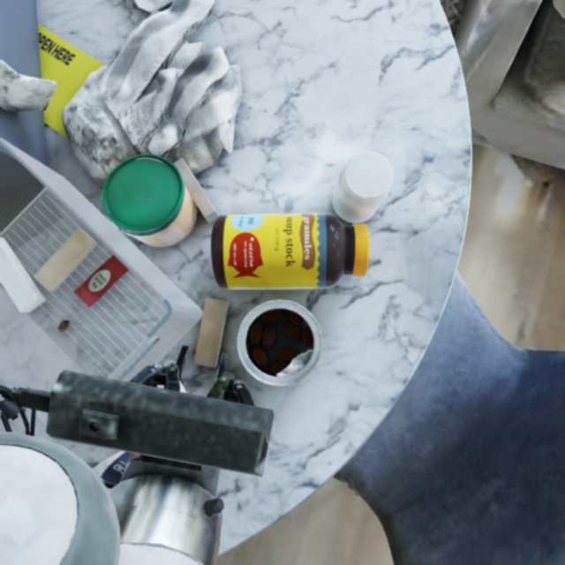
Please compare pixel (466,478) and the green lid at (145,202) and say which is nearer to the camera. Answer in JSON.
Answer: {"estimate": "green lid at (145,202)"}
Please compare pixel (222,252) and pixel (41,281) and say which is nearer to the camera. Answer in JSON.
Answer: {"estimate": "pixel (222,252)"}
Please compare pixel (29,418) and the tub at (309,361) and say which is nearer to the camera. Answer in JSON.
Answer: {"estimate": "tub at (309,361)"}
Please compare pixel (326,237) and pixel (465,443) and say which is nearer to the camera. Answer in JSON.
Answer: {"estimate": "pixel (326,237)"}
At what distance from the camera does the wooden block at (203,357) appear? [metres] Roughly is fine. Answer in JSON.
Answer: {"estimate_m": 0.47}
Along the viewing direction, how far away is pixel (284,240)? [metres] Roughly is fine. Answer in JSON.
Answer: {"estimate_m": 0.41}
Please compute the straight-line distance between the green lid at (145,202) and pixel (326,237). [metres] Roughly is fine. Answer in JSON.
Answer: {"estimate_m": 0.19}
